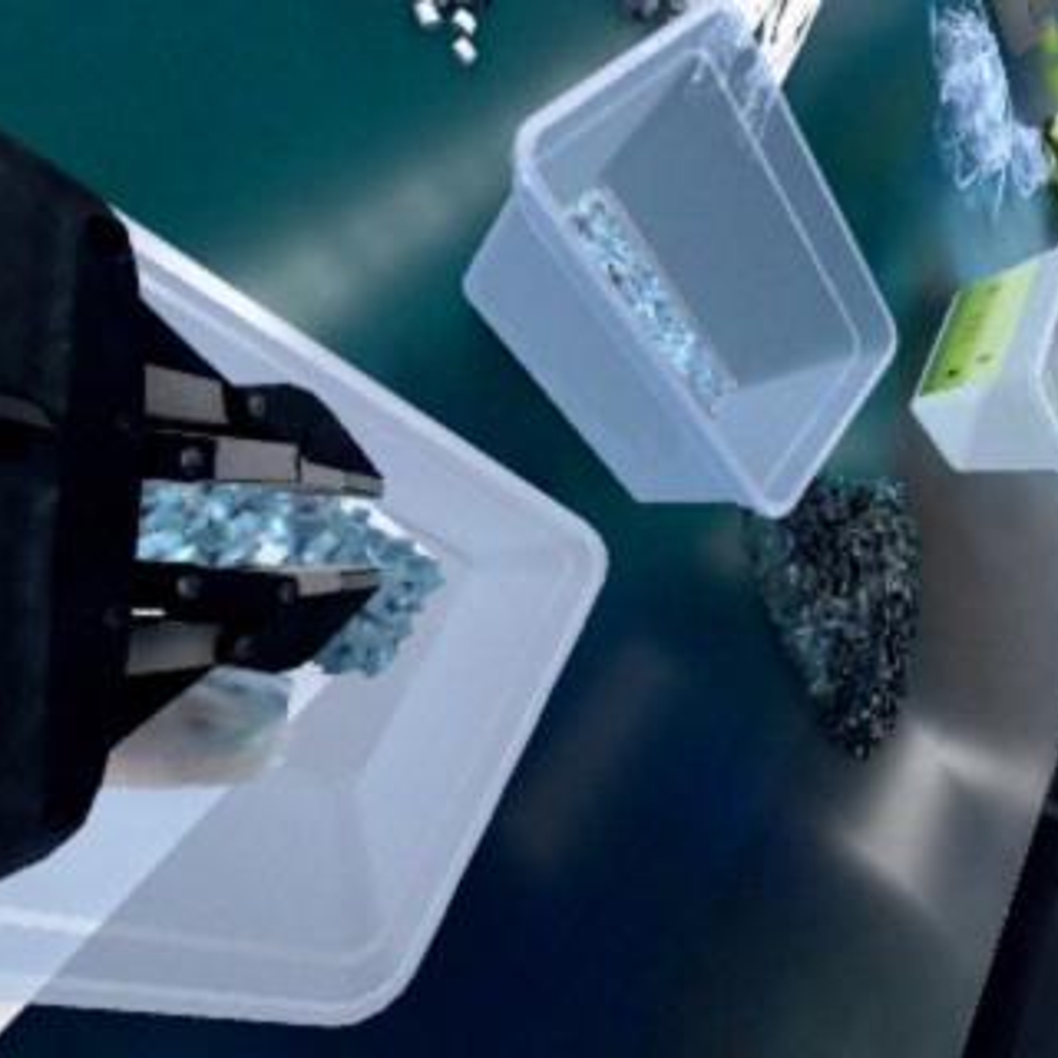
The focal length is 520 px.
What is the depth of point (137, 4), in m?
0.228
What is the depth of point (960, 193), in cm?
59.6
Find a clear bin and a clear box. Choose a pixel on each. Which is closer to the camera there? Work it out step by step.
Clear bin: at (712, 239), depth ≈ 32.9 cm
Clear box: at (1003, 352), depth ≈ 48.0 cm
Comparison: 32.9 < 48.0
Answer: clear bin
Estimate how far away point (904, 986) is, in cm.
53.3
